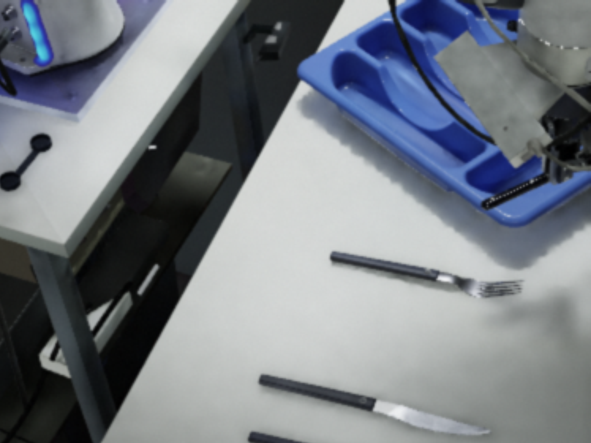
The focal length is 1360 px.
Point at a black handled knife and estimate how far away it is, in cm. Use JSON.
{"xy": [441, 426], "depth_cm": 124.0}
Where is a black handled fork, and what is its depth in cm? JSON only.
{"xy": [463, 283], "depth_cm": 135.4}
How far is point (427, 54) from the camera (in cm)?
156.2
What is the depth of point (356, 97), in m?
1.572
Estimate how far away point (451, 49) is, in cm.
117.5
